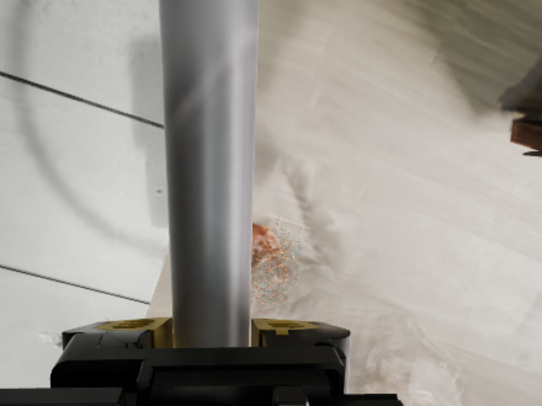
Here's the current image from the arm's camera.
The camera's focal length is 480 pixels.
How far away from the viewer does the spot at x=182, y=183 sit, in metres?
0.150 m
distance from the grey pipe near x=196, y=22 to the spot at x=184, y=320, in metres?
0.101 m
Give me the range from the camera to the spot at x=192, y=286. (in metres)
0.164 m
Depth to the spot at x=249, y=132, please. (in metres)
0.150 m
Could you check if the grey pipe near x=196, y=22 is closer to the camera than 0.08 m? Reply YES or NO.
NO
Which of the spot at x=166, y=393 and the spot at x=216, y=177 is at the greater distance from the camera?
the spot at x=216, y=177
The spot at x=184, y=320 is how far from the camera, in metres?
0.172 m
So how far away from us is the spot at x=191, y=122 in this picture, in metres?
0.141 m
